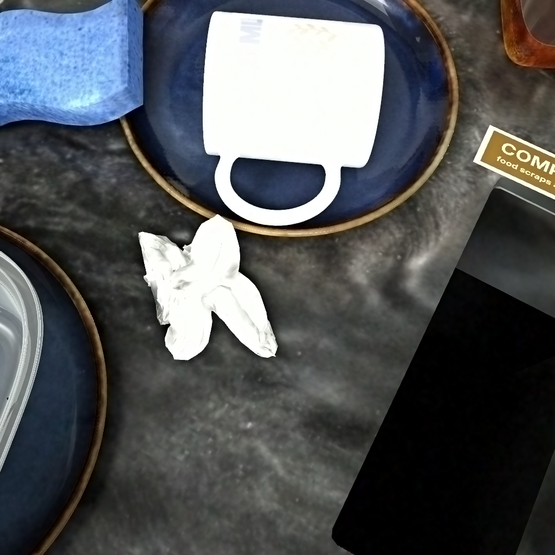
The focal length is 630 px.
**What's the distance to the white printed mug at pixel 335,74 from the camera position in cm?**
approx. 33.3 centimeters

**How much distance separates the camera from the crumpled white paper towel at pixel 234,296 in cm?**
approx. 36.3 centimeters

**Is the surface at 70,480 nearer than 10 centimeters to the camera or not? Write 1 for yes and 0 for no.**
0

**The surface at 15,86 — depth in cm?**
approx. 37.8 centimeters

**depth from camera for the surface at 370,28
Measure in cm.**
approx. 34.7 centimeters

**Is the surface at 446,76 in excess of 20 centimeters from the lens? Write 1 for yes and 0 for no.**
1

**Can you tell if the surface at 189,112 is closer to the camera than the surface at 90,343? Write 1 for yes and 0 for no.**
0

